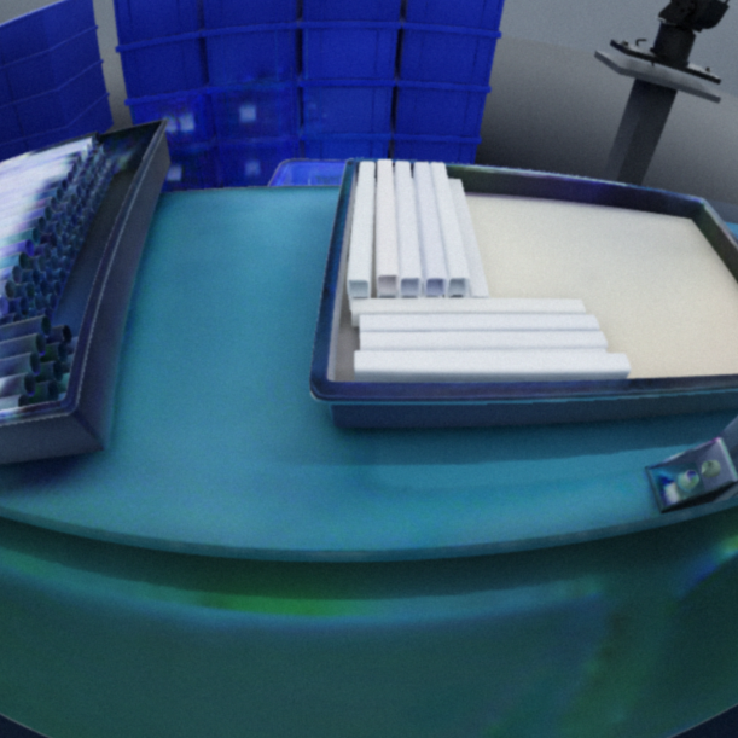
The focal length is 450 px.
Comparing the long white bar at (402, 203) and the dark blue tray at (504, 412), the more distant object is the long white bar.
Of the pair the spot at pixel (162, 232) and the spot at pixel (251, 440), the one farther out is the spot at pixel (162, 232).
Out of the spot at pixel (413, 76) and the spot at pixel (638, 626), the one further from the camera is the spot at pixel (413, 76).
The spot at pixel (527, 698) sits 26 cm from the camera.
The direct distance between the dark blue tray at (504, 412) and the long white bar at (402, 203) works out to 22 cm.
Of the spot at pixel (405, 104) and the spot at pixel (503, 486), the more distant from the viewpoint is the spot at pixel (405, 104).
